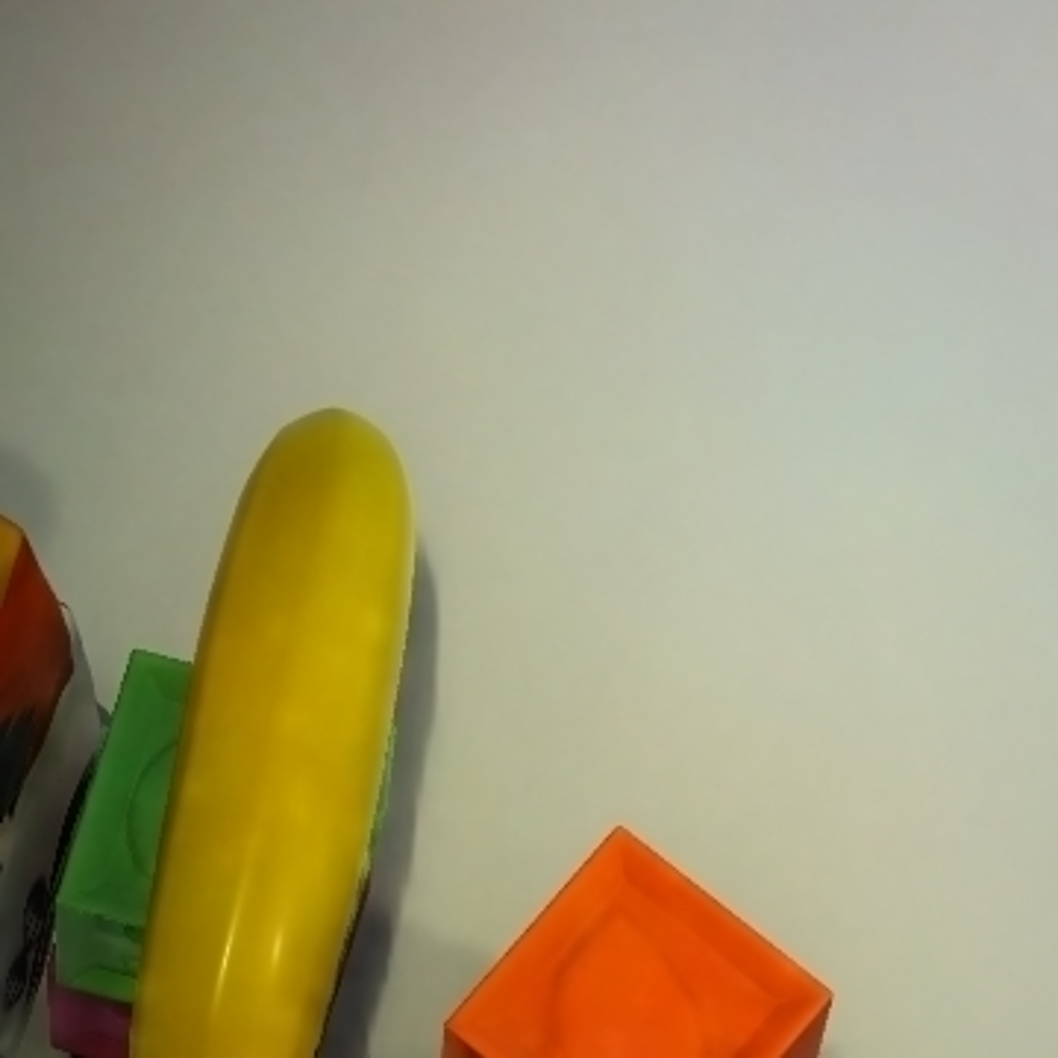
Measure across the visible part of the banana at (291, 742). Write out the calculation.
True size ≈ 3.9 cm
Edges: (182, 722), (384, 760)
Apparent size = √((384 − 182)² + (760 − 722)²) = 206 px
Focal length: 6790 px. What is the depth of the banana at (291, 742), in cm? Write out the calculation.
Depth = focal length × true size / apparent size = 6790 × 3.9 / 206 = 128.5 cm
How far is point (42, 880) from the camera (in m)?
1.374
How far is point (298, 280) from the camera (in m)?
1.464
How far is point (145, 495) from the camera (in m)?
1.443
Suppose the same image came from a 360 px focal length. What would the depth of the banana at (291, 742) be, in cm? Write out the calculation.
Depth = focal length × true size / apparent size = 360 × 3.9 / 206 = 6.8 cm
